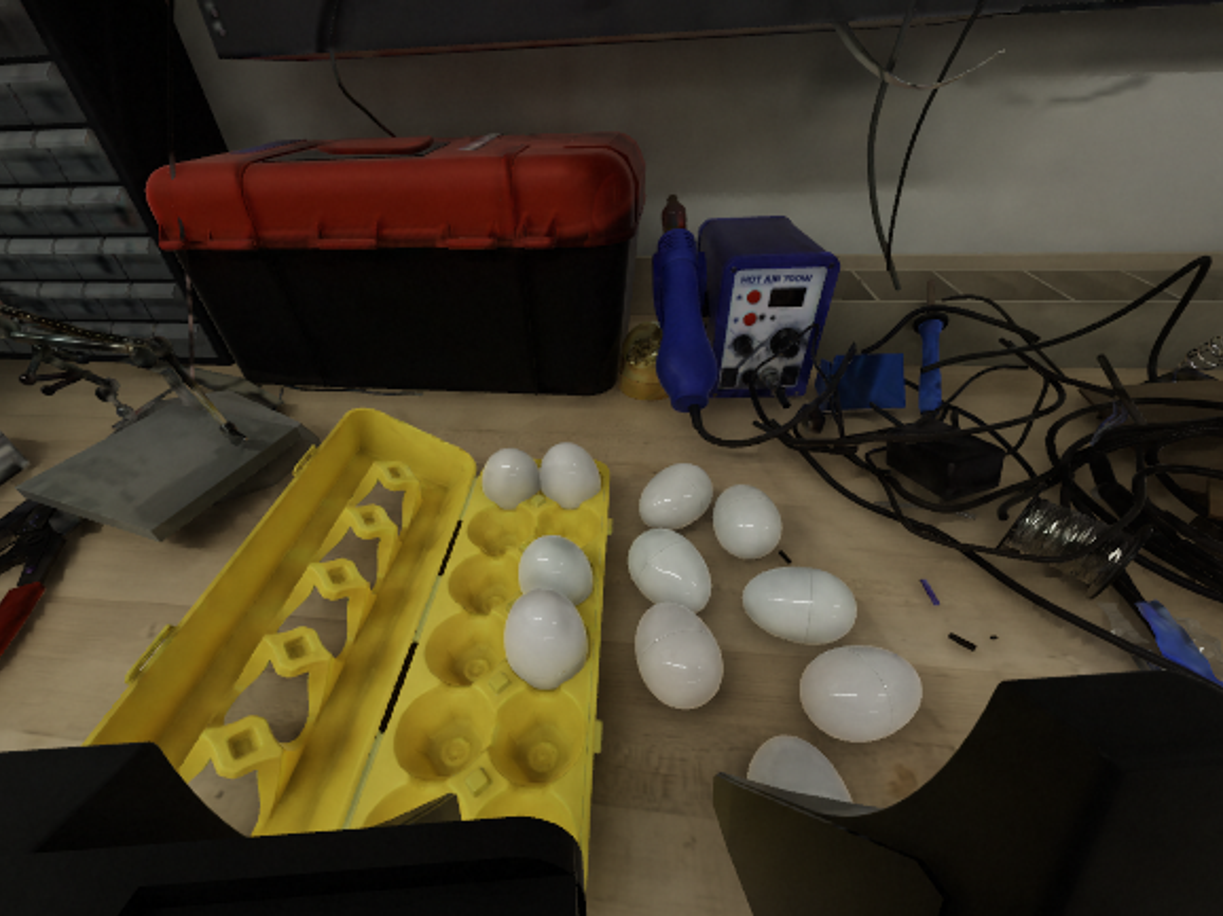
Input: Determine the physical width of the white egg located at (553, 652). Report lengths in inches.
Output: 1.8
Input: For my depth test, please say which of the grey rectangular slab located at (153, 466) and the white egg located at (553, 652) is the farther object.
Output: grey rectangular slab
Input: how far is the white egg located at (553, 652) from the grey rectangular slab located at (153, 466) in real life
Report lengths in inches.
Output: 15.1
